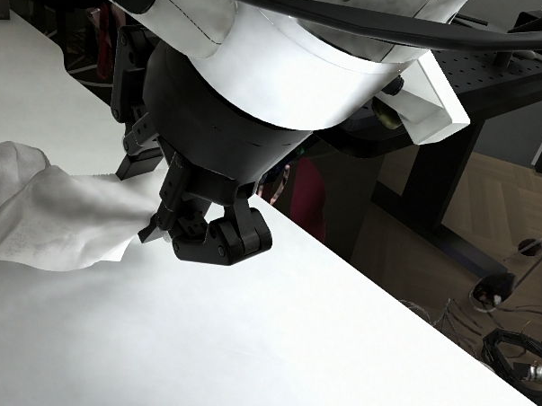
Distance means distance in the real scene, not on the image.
How far is the point at (337, 249) from the point at (203, 405)? Tell me briefly.
Roughly 116.1 cm.

How far is the point at (41, 404) from the point at (420, 374)? Tell me briefly.
Roughly 25.1 cm.

How far is the point at (416, 381) from the point at (172, 90)? Tell me briefly.
Roughly 28.5 cm.

Check: the point at (420, 374) nearer than 27 cm to camera?
Nope.

Looking at this photo, is the point at (330, 92) farther from the camera than the point at (416, 381)?
Nope.

How far off is the point at (41, 404) from whoever took this picture? Tell me briefly.
Depth: 33.9 cm.

what is distance of the point at (203, 405) to the camera
Tell me briefly.
Roughly 35.3 cm.

